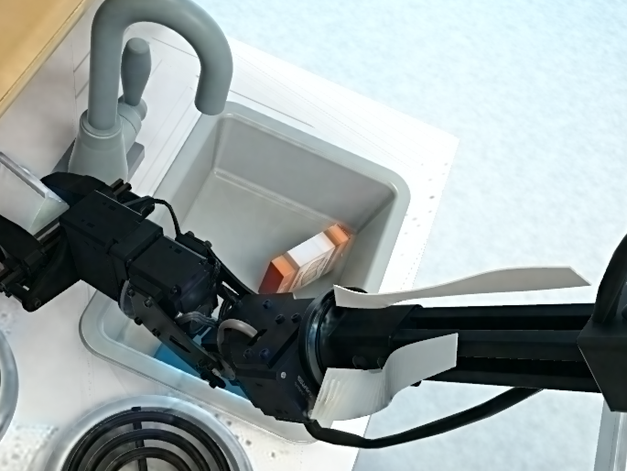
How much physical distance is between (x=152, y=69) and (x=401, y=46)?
1133 millimetres

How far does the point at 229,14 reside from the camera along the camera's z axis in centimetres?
164.5

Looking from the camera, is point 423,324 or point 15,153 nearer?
point 423,324

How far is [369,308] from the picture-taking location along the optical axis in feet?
1.03

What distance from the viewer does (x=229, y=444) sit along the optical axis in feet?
1.62

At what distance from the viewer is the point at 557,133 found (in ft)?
5.59

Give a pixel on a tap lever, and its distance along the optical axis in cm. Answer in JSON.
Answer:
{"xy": [135, 70], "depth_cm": 54.8}

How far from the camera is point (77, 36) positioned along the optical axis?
2.200ft

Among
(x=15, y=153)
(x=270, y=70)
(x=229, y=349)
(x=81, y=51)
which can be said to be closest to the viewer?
(x=229, y=349)

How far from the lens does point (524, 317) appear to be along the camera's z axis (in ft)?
0.88

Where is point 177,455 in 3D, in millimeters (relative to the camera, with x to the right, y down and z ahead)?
(-84, 135, 473)

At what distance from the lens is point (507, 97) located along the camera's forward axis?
5.665ft

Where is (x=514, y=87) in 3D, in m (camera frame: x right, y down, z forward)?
(0.421, -0.309, 1.751)

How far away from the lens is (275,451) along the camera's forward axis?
0.51 meters

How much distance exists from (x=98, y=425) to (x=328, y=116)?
0.34 metres

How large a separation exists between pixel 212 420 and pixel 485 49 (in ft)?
4.79

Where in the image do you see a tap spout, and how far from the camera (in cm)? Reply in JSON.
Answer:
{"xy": [105, 38], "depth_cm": 46.2}

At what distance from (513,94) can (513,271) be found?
155.0 centimetres
